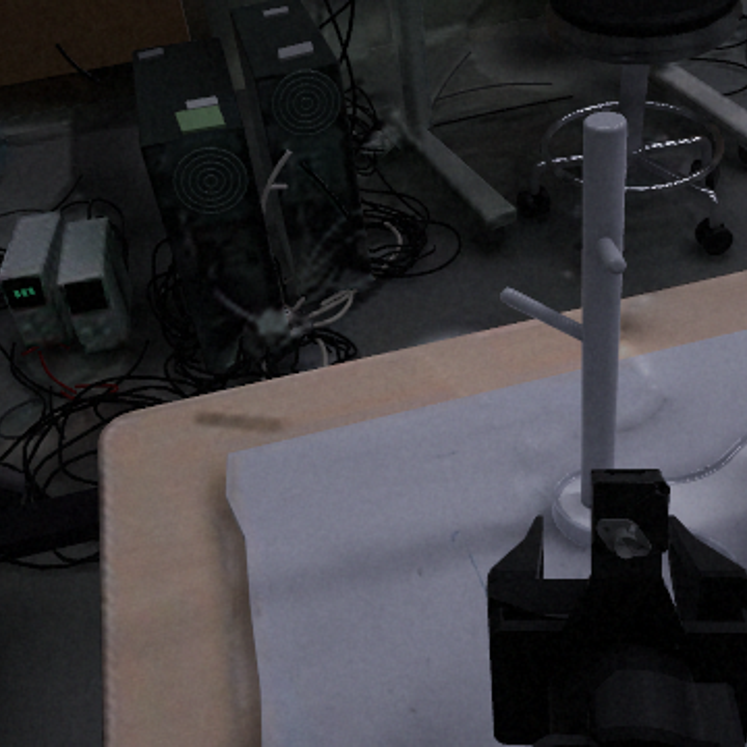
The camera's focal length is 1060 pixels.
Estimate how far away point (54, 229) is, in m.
2.048
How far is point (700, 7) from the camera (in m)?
1.695
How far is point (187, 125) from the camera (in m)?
1.667
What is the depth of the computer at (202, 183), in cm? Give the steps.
True span ≈ 54.7 cm
Edge pixels: (170, 43), (238, 339)
Span in pixels = √((238 - 170)² + (339 - 43)²) = 304 px
Distance from the camera = focal length · true span / span in pixels = 1060 · 54.7 / 304 = 190.7 cm
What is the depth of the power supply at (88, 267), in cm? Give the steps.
True span ≈ 26.8 cm
Edge pixels: (73, 222), (115, 350)
Span in pixels = √((115 - 73)² + (350 - 222)²) = 135 px
Distance from the camera = focal length · true span / span in pixels = 1060 · 26.8 / 135 = 210.4 cm
